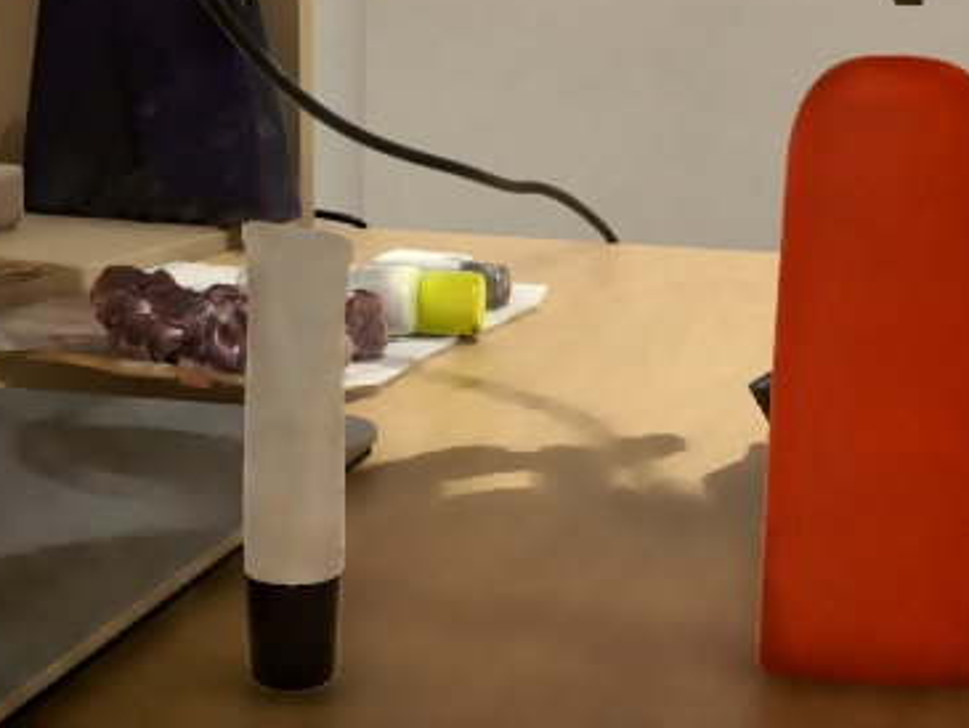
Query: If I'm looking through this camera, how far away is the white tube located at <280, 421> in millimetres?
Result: about 338 millimetres
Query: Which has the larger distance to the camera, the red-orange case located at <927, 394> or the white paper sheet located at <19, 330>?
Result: the white paper sheet
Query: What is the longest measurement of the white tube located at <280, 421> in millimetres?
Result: about 62 millimetres
